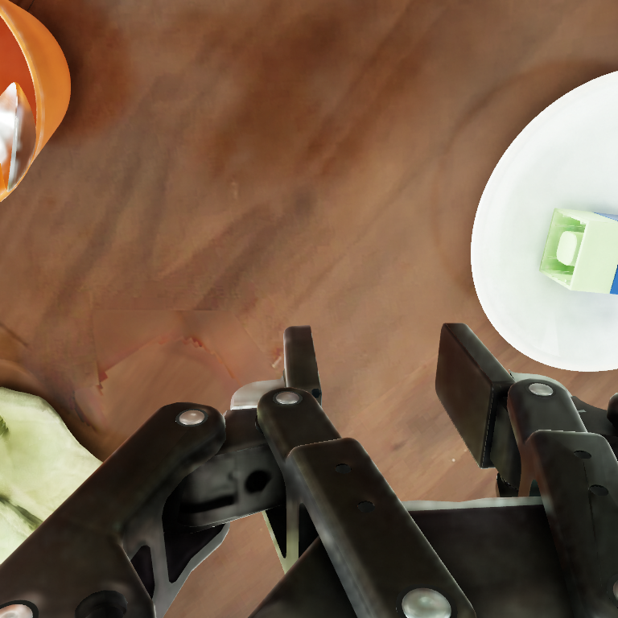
Question: How far into the scene is the light green block at (x=593, y=267), counting from the camera?
Answer: 0.278 m

Question: Looking at this photo, what's the depth of the surface at (x=548, y=590)?
Answer: 0.082 m

Question: Looking at this photo, what's the depth of the surface at (x=386, y=232)?
Answer: 0.302 m

Question: Please estimate how far the surface at (x=332, y=578) lies from the light green block at (x=593, y=267).
Answer: 0.235 m

Question: How far apart, point to point, are the surface at (x=144, y=505) and the surface at (x=175, y=483)?
Answer: 0.010 m

Question: The surface at (x=144, y=505) nearer to the lens than the surface at (x=223, y=301)? Answer yes or no.
Answer: yes

